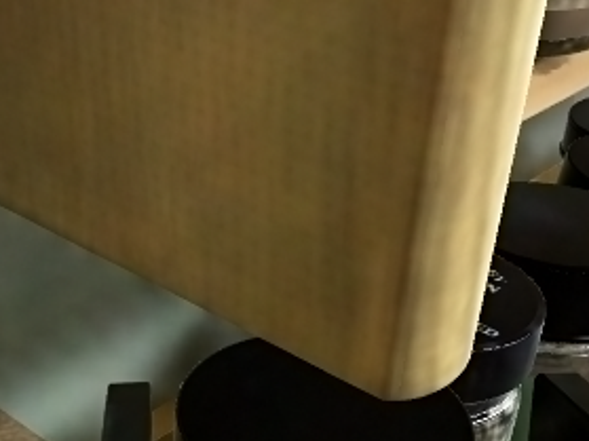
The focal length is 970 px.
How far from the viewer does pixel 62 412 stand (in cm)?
19.9

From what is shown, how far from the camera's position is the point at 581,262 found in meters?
0.22

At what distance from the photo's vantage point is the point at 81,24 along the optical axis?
0.11 meters

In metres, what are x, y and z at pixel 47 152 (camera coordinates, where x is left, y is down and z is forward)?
(0.031, -0.009, 0.121)

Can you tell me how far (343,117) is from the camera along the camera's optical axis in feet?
0.30

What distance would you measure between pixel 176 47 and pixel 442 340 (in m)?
0.04

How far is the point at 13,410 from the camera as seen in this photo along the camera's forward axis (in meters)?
0.19

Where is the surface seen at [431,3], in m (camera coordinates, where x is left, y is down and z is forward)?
(-0.011, -0.018, 0.083)

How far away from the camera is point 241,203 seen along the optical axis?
0.10 meters

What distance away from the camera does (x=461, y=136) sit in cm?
8.7

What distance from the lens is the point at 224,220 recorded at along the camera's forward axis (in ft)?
0.34

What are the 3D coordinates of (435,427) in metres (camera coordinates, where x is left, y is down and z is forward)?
(-0.023, 0.034, 0.164)

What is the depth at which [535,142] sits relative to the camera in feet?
1.21
